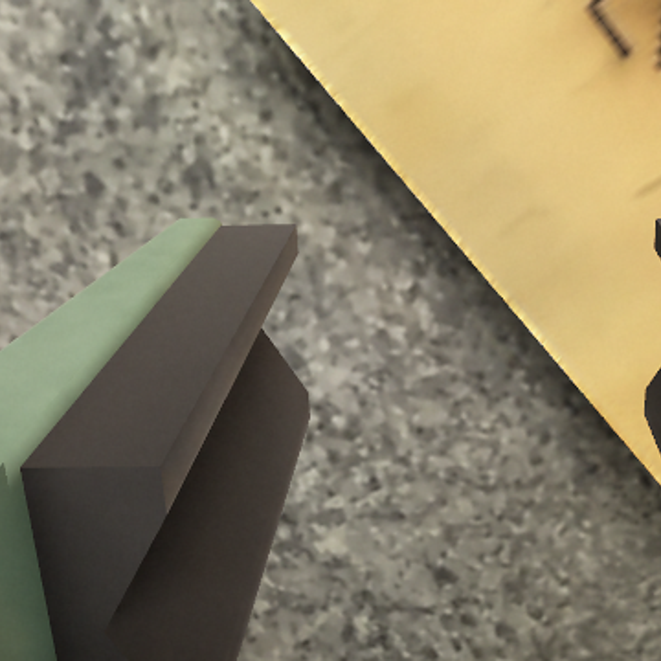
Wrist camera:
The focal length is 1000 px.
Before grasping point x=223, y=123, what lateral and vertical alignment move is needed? 4.0 cm to the left / 0.8 cm up.
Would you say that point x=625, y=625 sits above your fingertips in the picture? No.
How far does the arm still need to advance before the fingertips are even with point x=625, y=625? About 6.9 cm.
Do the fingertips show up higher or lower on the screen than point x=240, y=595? Higher.
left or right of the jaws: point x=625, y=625 Right.
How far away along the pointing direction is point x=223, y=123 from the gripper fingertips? About 7.0 cm.
